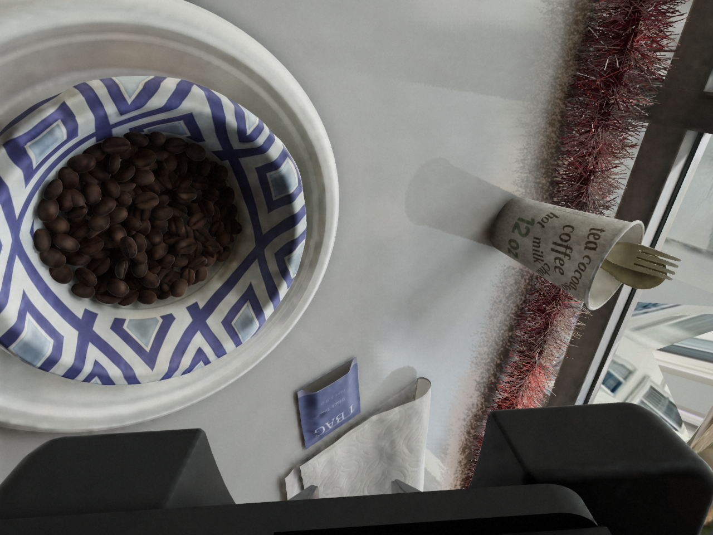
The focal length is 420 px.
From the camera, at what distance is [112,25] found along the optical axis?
164mm

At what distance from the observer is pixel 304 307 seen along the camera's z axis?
0.950 feet

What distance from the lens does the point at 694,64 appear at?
0.495 metres

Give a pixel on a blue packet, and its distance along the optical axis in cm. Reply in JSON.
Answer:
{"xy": [337, 399], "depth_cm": 38.7}

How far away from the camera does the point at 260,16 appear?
215 millimetres

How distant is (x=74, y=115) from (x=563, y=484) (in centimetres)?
18.2

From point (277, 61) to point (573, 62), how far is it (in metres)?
0.330

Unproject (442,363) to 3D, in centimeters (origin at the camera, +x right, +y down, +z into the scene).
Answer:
(10.1, 11.3, 49.9)

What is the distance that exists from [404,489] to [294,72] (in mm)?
214

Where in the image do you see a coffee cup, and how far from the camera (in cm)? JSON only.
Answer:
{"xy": [577, 248], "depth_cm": 36.9}

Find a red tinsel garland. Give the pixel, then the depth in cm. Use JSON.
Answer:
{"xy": [619, 43], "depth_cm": 39.3}

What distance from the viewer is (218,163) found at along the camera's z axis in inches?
8.84

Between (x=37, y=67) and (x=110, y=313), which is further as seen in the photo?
(x=110, y=313)

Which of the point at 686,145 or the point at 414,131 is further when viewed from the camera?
the point at 686,145

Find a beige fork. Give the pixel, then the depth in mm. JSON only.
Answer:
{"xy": [619, 252], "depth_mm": 399}

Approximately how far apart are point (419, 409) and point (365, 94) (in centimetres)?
33.0

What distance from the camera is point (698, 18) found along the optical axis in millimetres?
480

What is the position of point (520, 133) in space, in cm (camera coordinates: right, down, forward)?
(15.6, -12.7, 40.2)

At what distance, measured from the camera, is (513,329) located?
0.591 m

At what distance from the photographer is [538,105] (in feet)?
1.314

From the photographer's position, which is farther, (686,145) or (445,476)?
(445,476)
